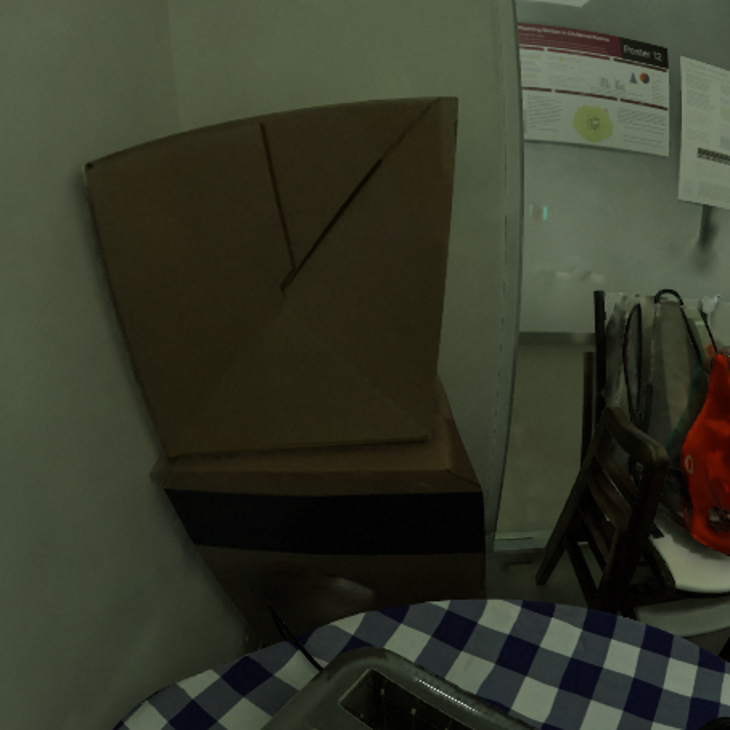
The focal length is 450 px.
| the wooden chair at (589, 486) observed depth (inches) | 35 |
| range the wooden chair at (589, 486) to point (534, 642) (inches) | 22 |
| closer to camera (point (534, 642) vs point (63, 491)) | point (534, 642) |
